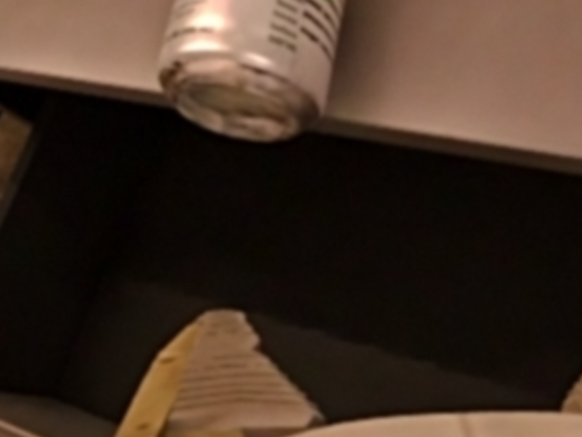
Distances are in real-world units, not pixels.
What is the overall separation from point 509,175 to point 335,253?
14.6cm

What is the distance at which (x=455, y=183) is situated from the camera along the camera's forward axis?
51.5 centimetres

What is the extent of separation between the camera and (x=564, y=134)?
0.244 metres

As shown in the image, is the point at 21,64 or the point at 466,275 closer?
the point at 21,64

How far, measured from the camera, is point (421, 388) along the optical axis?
478 millimetres

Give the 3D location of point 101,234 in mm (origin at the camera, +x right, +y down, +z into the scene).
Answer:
(-157, 14, 620)

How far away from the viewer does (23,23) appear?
394mm

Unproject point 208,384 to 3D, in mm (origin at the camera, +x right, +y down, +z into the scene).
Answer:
(-14, 30, 129)

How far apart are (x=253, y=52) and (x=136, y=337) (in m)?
0.399

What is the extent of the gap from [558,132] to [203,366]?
167 millimetres

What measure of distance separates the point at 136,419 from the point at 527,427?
6.7 centimetres

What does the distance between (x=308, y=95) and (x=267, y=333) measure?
31.7cm

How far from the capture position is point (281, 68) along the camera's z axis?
247 mm

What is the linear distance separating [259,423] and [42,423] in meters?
0.420

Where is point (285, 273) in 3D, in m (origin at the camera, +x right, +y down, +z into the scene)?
(-0.002, 0.044, 0.554)

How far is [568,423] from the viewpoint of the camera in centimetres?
7.4

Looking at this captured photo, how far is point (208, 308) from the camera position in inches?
22.62

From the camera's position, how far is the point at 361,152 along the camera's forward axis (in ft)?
1.836

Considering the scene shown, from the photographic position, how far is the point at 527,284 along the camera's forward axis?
468 millimetres
